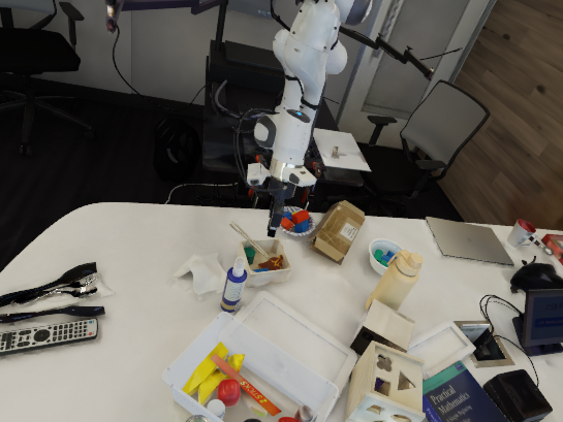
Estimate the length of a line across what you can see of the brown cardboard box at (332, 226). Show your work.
Physical size ≈ 14.4 cm
Edge pixels: (320, 220), (354, 239)
Size in the image = √((354 - 320)² + (239 - 220)²) = 39 px
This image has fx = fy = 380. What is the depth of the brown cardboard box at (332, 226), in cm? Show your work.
Depth = focal length · physical size / size in the image = 380 · 14.4 / 39 = 140.3 cm
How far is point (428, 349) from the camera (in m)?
1.122
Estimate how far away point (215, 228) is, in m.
1.267
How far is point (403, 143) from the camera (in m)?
2.777
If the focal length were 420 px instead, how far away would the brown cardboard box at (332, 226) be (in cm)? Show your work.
Depth = focal length · physical size / size in the image = 420 · 14.4 / 39 = 155.1 cm
